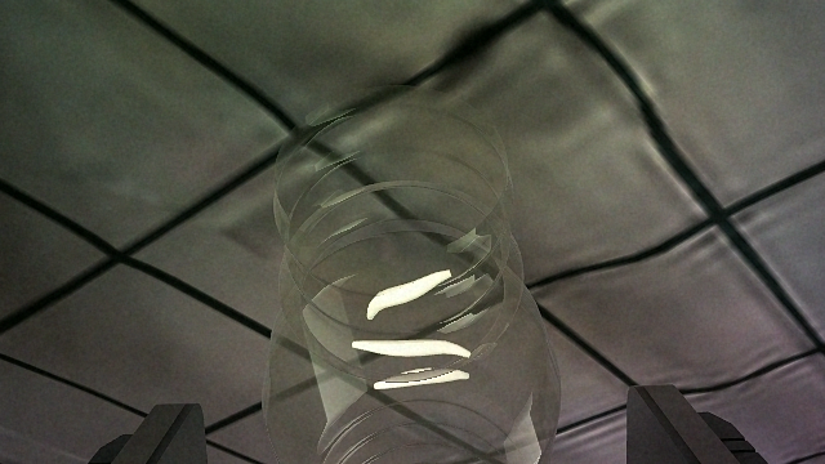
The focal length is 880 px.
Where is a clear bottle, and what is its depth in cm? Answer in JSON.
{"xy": [357, 370], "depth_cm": 9.2}
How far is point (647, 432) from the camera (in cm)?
13.7
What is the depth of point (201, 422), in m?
0.15
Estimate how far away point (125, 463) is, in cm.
12.3
